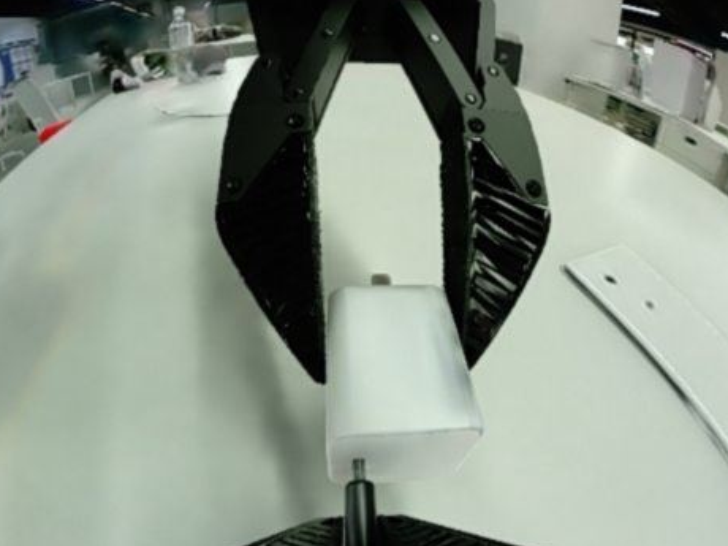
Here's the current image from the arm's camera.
What depth does the camera see the point at (399, 369) at? About 0.081 meters.
Going by depth from the camera, is the white charger adapter seen at (393, 424) the nearer one relative to the long white flat strip seen at (714, 402)? Return a boolean. True
Between the point at (469, 95) and the point at (692, 415), which is at greater depth? The point at (692, 415).
Range to the point at (429, 298)? About 0.100 meters.
Please report the distance between the lens and the point at (486, 220). About 0.095 meters.
What's the camera depth reading for the point at (413, 404)? About 0.074 meters.
Based on this photo, what's the distance between the white charger adapter seen at (393, 424) and the long white flat strip seen at (714, 402)? About 0.204 meters.
Is the point at (660, 328) less than 0.08 meters from the camera? Return a boolean. False
